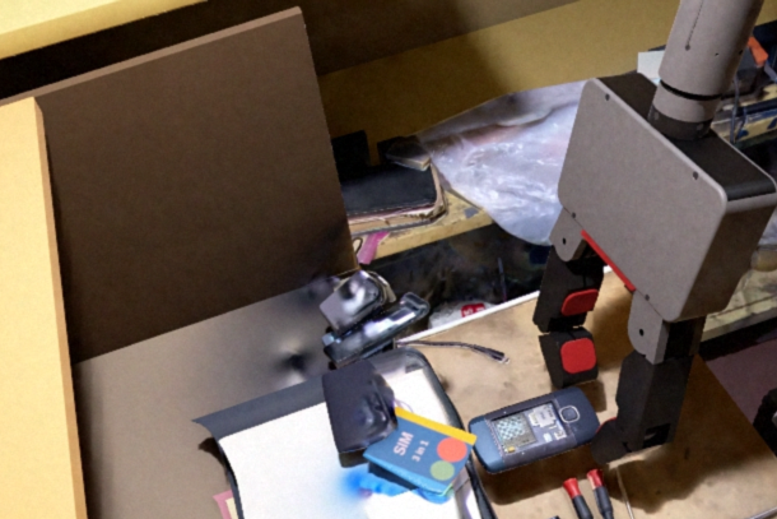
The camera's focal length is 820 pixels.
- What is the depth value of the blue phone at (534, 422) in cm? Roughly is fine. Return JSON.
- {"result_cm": 76}
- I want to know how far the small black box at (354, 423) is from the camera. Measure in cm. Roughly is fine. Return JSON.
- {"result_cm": 62}
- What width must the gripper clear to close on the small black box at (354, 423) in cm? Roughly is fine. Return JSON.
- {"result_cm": 5}
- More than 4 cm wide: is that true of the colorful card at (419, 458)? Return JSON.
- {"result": true}
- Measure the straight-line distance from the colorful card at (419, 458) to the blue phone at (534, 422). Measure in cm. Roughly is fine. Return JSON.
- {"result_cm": 19}
